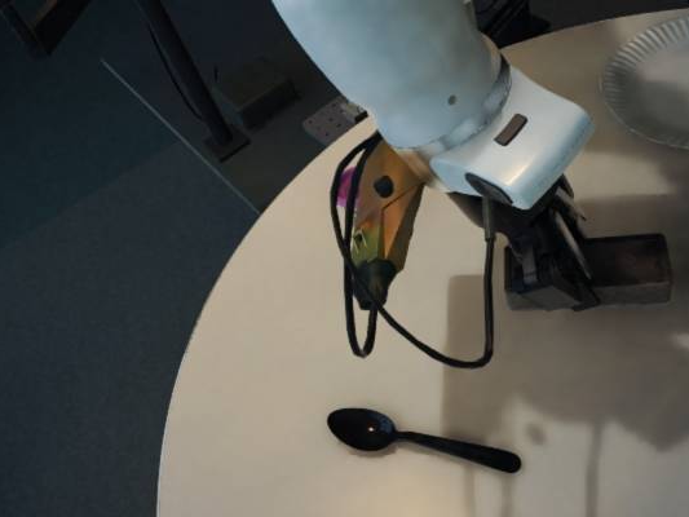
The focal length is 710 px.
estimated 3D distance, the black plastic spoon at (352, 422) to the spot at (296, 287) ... 169 mm
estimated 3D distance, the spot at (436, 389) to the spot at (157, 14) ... 721 mm
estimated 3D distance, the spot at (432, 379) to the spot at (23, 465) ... 1844 mm
